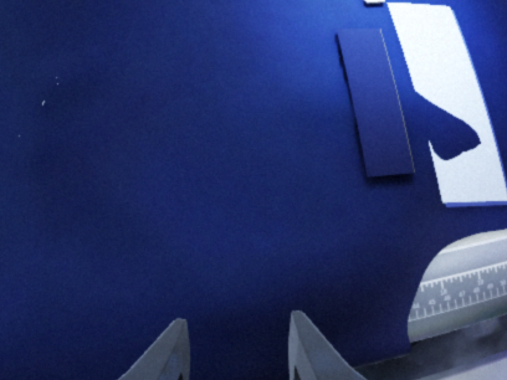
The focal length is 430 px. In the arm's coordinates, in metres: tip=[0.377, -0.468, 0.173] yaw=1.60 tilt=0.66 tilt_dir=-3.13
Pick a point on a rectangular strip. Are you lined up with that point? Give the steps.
Rectangular strip: at (435, 35)
Spot straight below the gripper: (238, 312)
Error right in the picture ~ 0.121 m
Error up in the picture ~ 0.169 m
Picture right, in the arm's axes = (cos(yaw), sin(yaw)) = (cos(1.60), sin(1.60)) = (-0.029, 1.000)
Picture up, in the arm's axes = (-sin(yaw), cos(yaw)) = (-1.000, -0.029)
Move = error right * picture right + error up * picture up = 0.121 * (-0.029, 1.000) + 0.169 * (-1.000, -0.029) = (-0.173, 0.116) m
Goal = tip + move = (0.377, -0.468) + (-0.173, 0.116) = (0.204, -0.352) m
Length of the move = sqrt((-0.173)**2 + 0.116**2) = 0.208 m
Lined up (within 0.02 m)? 0.208 >= 0.02, so no
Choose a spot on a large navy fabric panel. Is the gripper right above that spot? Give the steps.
Large navy fabric panel: at (105, 165)
Spot straight below the gripper: (238, 312)
Error right in the picture ~ -0.074 m
Error up in the picture ~ 0.074 m
Picture right, in the arm's axes = (cos(yaw), sin(yaw)) = (cos(1.60), sin(1.60)) = (-0.029, 1.000)
Picture up, in the arm's axes = (-sin(yaw), cos(yaw)) = (-1.000, -0.029)
Move = error right * picture right + error up * picture up = -0.074 * (-0.029, 1.000) + 0.074 * (-1.000, -0.029) = (-0.072, -0.076) m
Goal = tip + move = (0.377, -0.468) + (-0.072, -0.076) = (0.305, -0.544) m
Length of the move = sqrt((-0.072)**2 + (-0.076)**2) = 0.105 m
Lined up (within 0.02 m)? 0.105 >= 0.02, so no
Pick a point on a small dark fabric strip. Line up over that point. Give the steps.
Small dark fabric strip: at (360, 57)
Spot straight below the gripper: (238, 312)
Error right in the picture ~ 0.068 m
Error up in the picture ~ 0.143 m
Picture right, in the arm's axes = (cos(yaw), sin(yaw)) = (cos(1.60), sin(1.60)) = (-0.029, 1.000)
Picture up, in the arm's axes = (-sin(yaw), cos(yaw)) = (-1.000, -0.029)
Move = error right * picture right + error up * picture up = 0.068 * (-0.029, 1.000) + 0.143 * (-1.000, -0.029) = (-0.145, 0.064) m
Goal = tip + move = (0.377, -0.468) + (-0.145, 0.064) = (0.232, -0.404) m
Length of the move = sqrt((-0.145)**2 + 0.064**2) = 0.158 m
Lined up before the move (within 0.02 m)? 0.158 >= 0.02, so no
